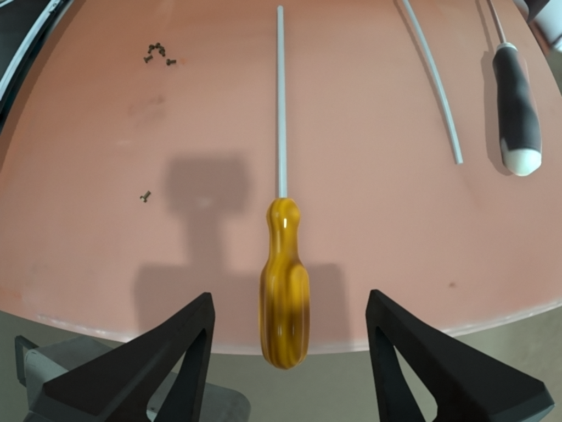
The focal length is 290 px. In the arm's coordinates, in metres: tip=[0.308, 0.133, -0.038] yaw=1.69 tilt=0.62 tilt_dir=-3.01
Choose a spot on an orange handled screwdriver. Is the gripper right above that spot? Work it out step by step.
Orange handled screwdriver: pixel (276, 296)
Where the gripper would land: (289, 300)
Gap right in the image ≈ -0.006 m
Gap up in the image ≈ 0.002 m
Image right, in the arm's axes = (cos(yaw), sin(yaw)) = (cos(1.69), sin(1.69)) = (-0.119, 0.993)
Image up, in the arm's axes = (-sin(yaw), cos(yaw)) = (-0.993, -0.119)
Move = gap right × image right + gap up × image up = -0.006 × (-0.119, 0.993) + 0.002 × (-0.993, -0.119) = (-0.001, -0.006) m
Target = tip + move = (0.308, 0.133) + (-0.001, -0.006) = (0.307, 0.127) m
Distance to move = √((-0.001)² + (-0.006)²) = 0.006 m
Lined up (within 0.02 m)? 0.006 < 0.02, so yes
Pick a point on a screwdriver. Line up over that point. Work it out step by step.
Screwdriver: pixel (520, 102)
Where the gripper would land: (289, 300)
Gap right in the image ≈ 0.150 m
Gap up in the image ≈ 0.112 m
Image right, in the arm's axes = (cos(yaw), sin(yaw)) = (cos(1.69), sin(1.69)) = (-0.119, 0.993)
Image up, in the arm's axes = (-sin(yaw), cos(yaw)) = (-0.993, -0.119)
Move = gap right × image right + gap up × image up = 0.150 × (-0.119, 0.993) + 0.112 × (-0.993, -0.119) = (-0.129, 0.136) m
Target = tip + move = (0.308, 0.133) + (-0.129, 0.136) = (0.179, 0.269) m
Distance to move = √((-0.129)² + 0.136²) = 0.187 m
Lined up before the move (within 0.02 m)? 0.187 ≥ 0.02, so no
